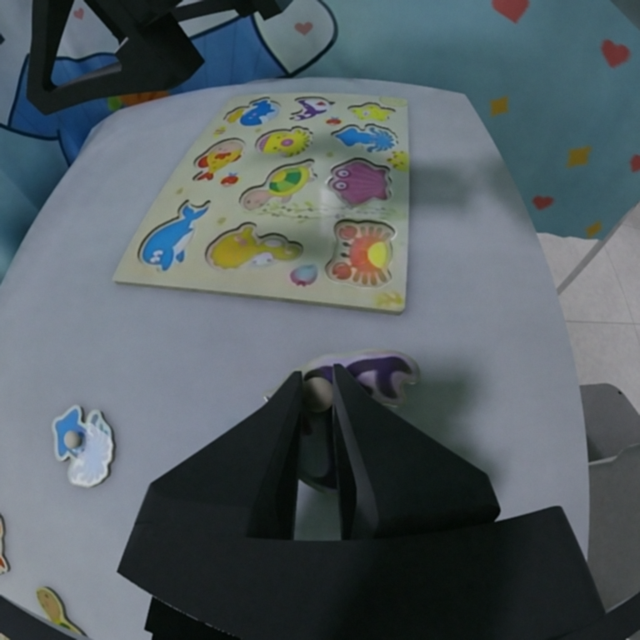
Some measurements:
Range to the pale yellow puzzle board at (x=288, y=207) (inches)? 9.7 in
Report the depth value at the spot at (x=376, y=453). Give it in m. 0.053 m
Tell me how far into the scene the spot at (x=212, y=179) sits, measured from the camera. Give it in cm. 27.1 cm
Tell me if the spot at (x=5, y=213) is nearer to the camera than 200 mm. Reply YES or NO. NO
